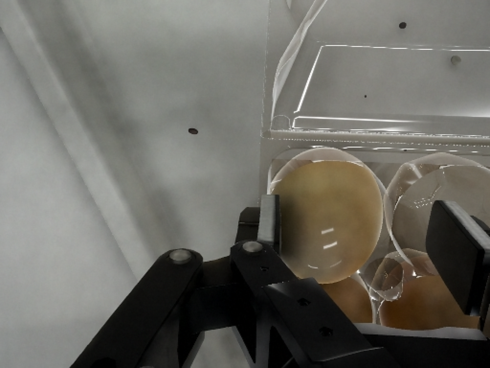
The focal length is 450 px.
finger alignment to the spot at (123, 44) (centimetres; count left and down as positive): [9.5, -5.8]
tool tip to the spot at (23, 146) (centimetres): 15.9
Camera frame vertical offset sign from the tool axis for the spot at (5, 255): down
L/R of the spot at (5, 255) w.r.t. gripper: left
